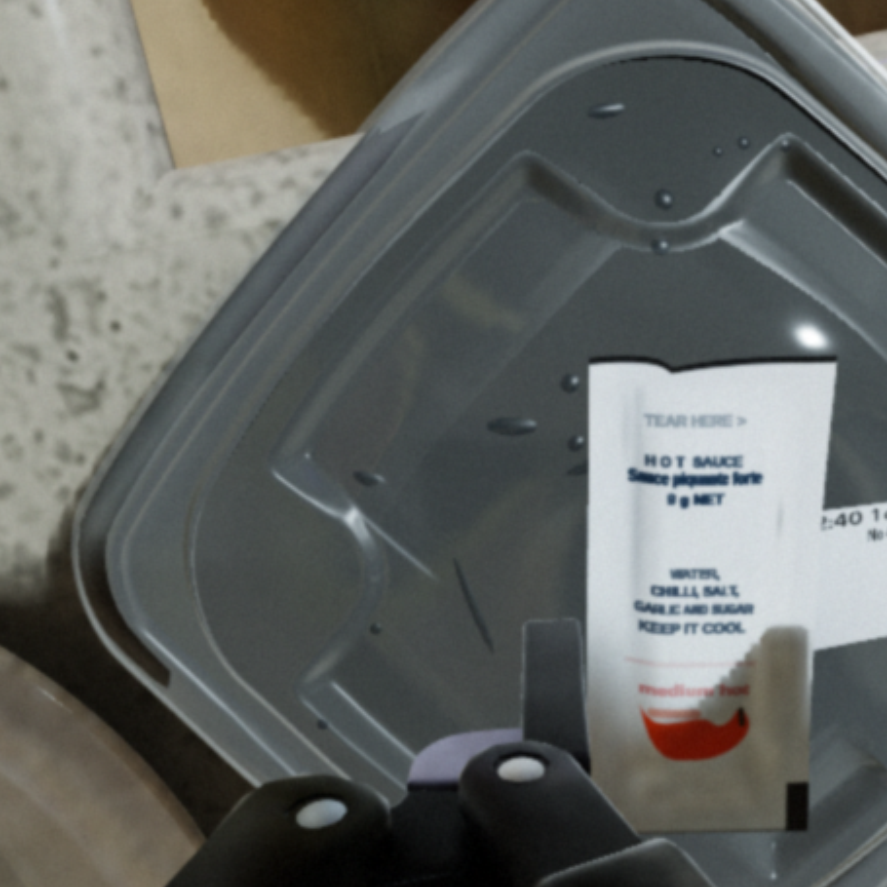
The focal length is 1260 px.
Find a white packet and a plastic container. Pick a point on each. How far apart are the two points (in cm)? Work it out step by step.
White packet: at (657, 671), depth ≈ 21.0 cm
Plastic container: at (131, 464), depth ≈ 20.7 cm
Offset across the image ≈ 9.3 cm
Depth offset = 21.0 − 20.7 = 0.3 cm
Straight-line distance = √(offset across the image² + depth offset²) = √(9.3² + 0.3²) = 9.3 cm
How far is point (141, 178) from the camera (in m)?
0.258
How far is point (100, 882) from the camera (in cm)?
26.1
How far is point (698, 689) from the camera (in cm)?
21.1
